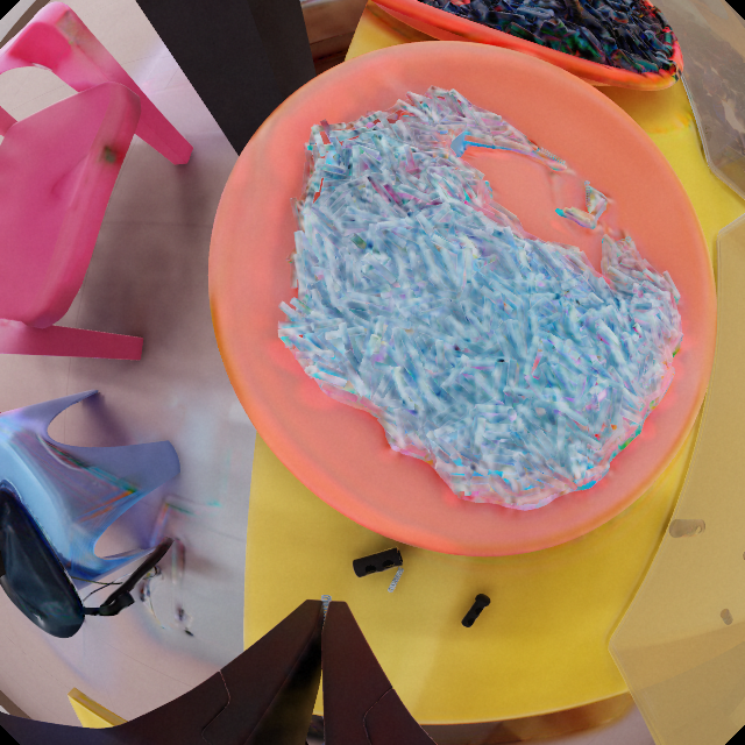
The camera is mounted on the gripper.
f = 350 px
Prompt: Gripper pointing at the round coral-pink plate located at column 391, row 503 with under 0.011 meters of offset from its axis? (yes/no)
Response: No.

Prompt: Project the fingertip-to-round coral-pink plate vector onto the approach axis: how long is it?
Response: Roughly 0.035 meters.

